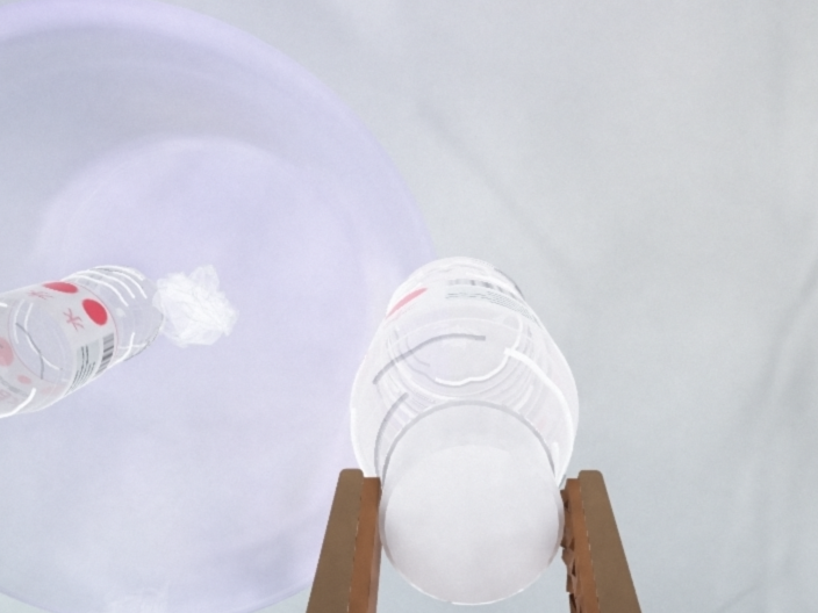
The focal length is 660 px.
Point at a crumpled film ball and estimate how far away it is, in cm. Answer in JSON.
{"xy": [201, 294], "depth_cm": 39.9}
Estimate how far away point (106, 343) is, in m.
0.354
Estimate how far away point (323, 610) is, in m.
0.102
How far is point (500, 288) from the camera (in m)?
0.203
